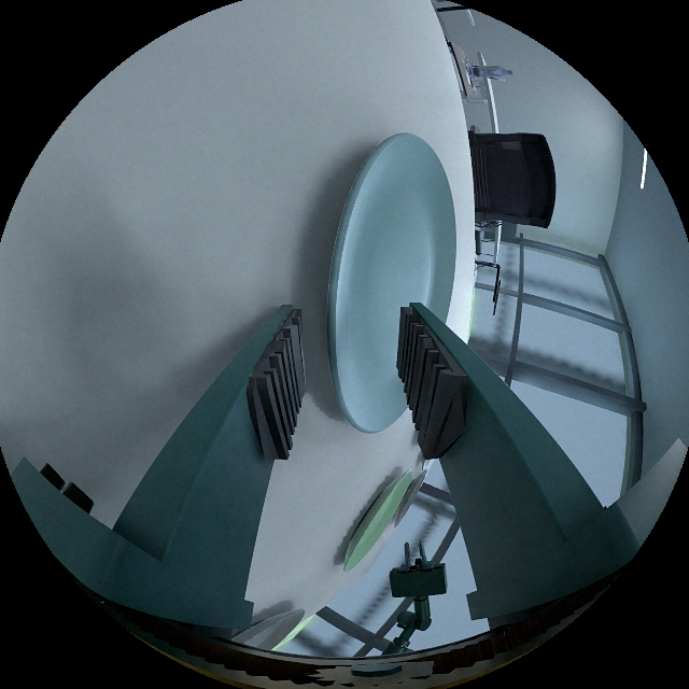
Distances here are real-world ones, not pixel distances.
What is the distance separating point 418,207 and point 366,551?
461 millimetres

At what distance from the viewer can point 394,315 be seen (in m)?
0.15

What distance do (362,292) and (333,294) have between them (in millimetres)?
41

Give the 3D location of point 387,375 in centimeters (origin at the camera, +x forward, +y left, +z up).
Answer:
(16.2, -2.8, -2.0)

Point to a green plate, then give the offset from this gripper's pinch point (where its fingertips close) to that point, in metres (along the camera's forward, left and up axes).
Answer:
[362, 548], offset (0.217, -0.026, -0.328)

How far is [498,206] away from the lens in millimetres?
926

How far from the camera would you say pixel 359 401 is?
12.2 cm

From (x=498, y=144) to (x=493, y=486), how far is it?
138.4cm

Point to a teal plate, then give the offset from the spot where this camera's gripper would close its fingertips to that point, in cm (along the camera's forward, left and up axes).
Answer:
(401,254), offset (5.2, -3.0, 5.0)

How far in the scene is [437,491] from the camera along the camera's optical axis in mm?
1443

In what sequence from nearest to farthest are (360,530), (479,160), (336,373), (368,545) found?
1. (336,373)
2. (360,530)
3. (368,545)
4. (479,160)

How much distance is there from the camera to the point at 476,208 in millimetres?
1009

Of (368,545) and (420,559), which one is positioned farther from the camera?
(420,559)

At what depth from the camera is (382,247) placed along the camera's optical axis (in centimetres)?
11.6

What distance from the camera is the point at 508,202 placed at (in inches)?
34.60

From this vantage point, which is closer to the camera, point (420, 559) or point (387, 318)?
point (387, 318)

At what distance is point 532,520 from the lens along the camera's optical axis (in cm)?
1.7

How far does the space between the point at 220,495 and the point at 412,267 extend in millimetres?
161

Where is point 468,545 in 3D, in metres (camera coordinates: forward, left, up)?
(0.030, -0.022, -0.036)
